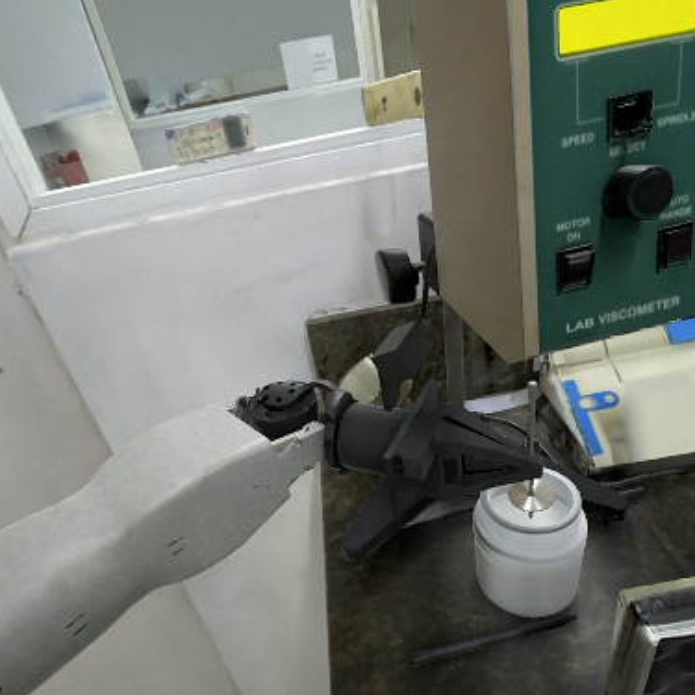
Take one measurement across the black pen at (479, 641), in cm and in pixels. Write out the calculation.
Real size ≈ 14.1 cm
Opposite edges: (411, 660), (576, 616)
Apparent size = √((576 - 411)² + (660 - 616)²) = 171 px
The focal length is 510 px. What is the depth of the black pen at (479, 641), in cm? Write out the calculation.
Distance from the camera = focal length · real size / apparent size = 510 · 14.1 / 171 = 42.1 cm
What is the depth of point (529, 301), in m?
0.23
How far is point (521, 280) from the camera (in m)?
0.23
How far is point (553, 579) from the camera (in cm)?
39.6
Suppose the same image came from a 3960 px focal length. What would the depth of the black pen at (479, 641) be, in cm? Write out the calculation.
Distance from the camera = focal length · real size / apparent size = 3960 · 14.1 / 171 = 326.5 cm
